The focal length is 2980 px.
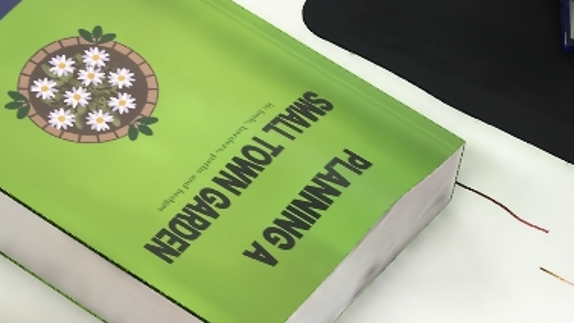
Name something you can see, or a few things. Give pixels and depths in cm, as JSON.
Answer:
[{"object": "green book", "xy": [230, 239], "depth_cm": 141.6}]

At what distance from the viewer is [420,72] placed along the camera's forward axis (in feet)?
5.133

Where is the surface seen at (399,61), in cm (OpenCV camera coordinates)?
(5.9, -5.2, 156.8)

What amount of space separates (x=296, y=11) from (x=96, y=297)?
0.236 meters

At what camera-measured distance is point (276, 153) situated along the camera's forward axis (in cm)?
145.1

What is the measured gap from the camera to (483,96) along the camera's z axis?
1558 millimetres

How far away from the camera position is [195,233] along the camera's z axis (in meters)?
1.418

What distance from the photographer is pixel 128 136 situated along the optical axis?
4.776ft

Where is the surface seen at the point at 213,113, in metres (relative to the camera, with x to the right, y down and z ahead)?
(-0.036, -0.024, 1.467)

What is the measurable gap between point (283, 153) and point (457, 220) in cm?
10.7

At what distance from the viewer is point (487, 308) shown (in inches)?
57.74

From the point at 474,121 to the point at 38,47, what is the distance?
0.762 ft

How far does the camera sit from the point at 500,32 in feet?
5.215

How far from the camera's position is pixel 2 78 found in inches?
57.98

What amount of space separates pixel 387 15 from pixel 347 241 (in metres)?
0.208
